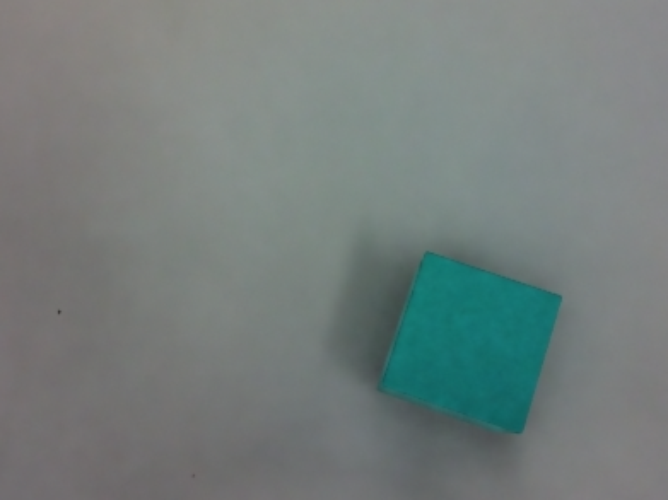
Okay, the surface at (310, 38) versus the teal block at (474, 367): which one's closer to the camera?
The teal block at (474, 367)

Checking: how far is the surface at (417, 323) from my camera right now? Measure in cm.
~23 cm

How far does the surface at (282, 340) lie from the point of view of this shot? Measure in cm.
~27 cm

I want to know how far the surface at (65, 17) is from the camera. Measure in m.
~0.29 m

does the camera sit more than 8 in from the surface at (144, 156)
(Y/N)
Y

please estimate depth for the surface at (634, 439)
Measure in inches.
~10 in

